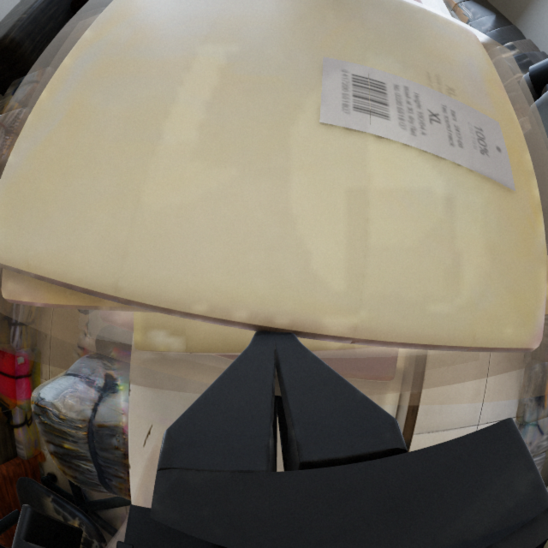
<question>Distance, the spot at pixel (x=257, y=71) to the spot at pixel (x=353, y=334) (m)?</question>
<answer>0.111</answer>
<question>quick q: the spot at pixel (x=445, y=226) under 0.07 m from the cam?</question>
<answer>No.</answer>
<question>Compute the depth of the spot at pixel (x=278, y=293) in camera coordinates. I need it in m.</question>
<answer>0.087</answer>
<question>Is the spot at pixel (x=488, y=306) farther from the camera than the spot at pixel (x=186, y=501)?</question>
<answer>Yes.</answer>
